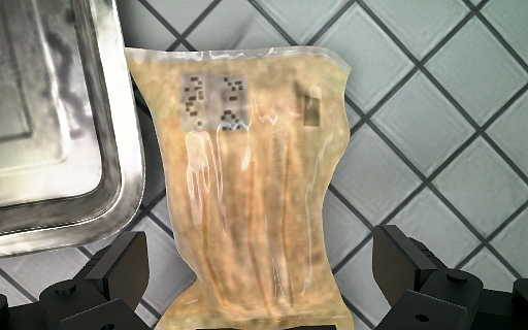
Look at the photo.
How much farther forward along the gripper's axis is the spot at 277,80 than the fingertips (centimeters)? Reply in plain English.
Looking down the gripper's axis, the fingertips are behind the spot at 277,80 by 3.3 cm.
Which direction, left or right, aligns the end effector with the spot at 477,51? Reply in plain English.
Measured against the claw, the spot at 477,51 lies right.
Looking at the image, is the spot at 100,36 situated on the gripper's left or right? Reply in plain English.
The lateral correction needed for the spot at 100,36 is to the left.
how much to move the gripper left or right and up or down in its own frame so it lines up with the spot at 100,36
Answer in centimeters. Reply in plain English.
To line the gripper up with the spot at 100,36 in its own frame, it should move 7.1 cm left and 8.3 cm up.
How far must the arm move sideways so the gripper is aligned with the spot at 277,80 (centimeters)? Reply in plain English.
The off-center distance of the spot at 277,80 from the gripper centerline is 0.8 cm right.
